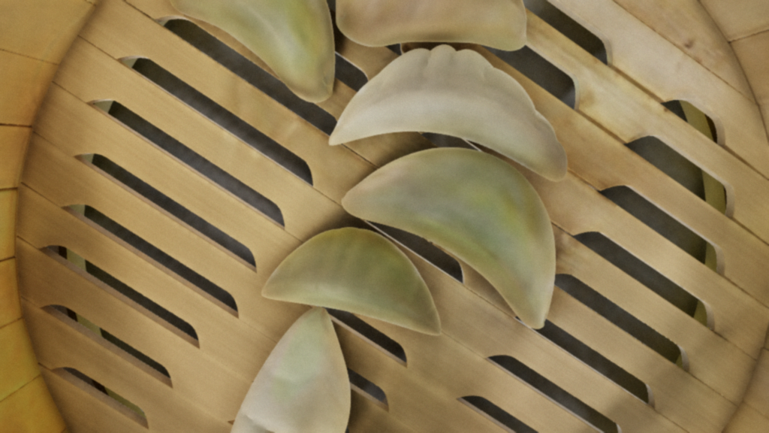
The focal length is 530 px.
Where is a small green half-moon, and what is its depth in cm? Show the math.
Position in the image: (328, 262)
Edge pixels: (351, 311), (369, 230)
Span in the image = sqrt((369 - 351)^2 + (311 - 230)^2) = 83 px
Physical span ≈ 2.1 cm
Depth = focal length * physical span / span in the image = 530 * 2.1 / 83 = 13.4 cm
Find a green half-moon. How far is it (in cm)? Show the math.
Position in the image: (508, 210)
Edge pixels: (388, 163), (555, 268)
Span in the image = sqrt((555 - 388)^2 + (268 - 163)^2) = 197 px
Physical span ≈ 4.8 cm
Depth = focal length * physical span / span in the image = 530 * 4.8 / 197 = 12.9 cm
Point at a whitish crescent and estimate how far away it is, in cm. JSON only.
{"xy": [484, 111], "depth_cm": 11.5}
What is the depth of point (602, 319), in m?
0.150
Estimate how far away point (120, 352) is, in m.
0.150
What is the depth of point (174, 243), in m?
0.145
